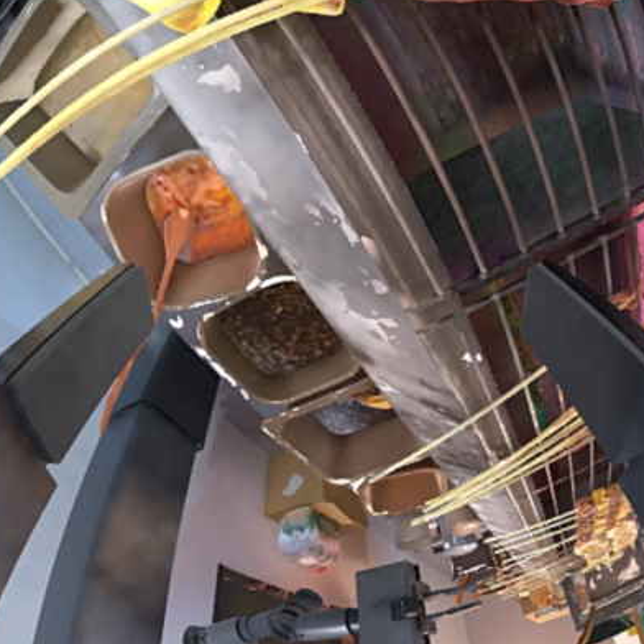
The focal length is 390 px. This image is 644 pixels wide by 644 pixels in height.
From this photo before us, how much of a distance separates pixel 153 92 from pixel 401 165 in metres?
0.208

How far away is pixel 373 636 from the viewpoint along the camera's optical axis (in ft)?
1.341

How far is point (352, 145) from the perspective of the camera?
5.71 inches

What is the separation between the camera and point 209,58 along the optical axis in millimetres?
139

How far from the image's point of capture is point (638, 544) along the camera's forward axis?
1.625 feet

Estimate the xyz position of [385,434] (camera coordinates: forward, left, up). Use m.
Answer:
(0.517, -0.085, -0.155)

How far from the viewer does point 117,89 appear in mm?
89

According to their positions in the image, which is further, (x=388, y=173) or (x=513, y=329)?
(x=513, y=329)

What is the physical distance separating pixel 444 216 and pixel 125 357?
0.704 ft

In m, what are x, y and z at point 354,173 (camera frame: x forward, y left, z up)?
(0.152, -0.013, 0.061)

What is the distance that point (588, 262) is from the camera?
13.91 inches

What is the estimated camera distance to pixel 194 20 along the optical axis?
0.303ft

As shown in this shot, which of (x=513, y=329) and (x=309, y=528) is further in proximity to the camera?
(x=309, y=528)

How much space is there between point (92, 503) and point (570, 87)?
773 mm

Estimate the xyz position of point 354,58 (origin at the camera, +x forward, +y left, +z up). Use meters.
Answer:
(0.253, -0.022, 0.202)

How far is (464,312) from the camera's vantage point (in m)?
0.175

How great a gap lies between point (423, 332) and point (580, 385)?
128 millimetres

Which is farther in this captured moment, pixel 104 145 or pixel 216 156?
pixel 104 145

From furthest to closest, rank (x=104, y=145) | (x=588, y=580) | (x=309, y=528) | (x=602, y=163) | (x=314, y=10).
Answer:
(x=309, y=528)
(x=588, y=580)
(x=104, y=145)
(x=602, y=163)
(x=314, y=10)

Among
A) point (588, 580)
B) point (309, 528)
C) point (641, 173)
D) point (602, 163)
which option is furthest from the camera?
point (309, 528)

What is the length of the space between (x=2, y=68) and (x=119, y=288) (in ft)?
1.148

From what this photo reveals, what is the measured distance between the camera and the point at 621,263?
1.105 ft

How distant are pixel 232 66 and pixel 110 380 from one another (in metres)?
0.139
